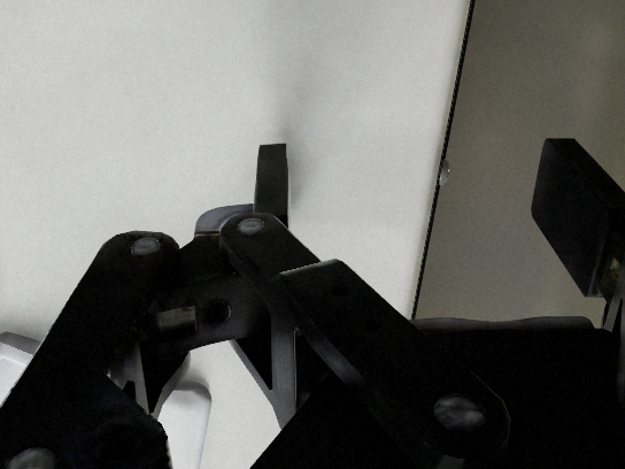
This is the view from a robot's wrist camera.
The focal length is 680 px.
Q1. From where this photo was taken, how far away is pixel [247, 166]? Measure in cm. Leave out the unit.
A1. 17.6

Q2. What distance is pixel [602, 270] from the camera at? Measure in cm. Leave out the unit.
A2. 14.0

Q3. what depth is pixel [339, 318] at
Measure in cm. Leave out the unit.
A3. 9.3

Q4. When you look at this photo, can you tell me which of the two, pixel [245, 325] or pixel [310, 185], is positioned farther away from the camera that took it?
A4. pixel [310, 185]

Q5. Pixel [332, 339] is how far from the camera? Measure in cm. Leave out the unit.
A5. 9.0

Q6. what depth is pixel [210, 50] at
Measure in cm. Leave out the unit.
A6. 17.9

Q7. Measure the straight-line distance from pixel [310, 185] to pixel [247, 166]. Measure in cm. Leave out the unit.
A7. 1.8

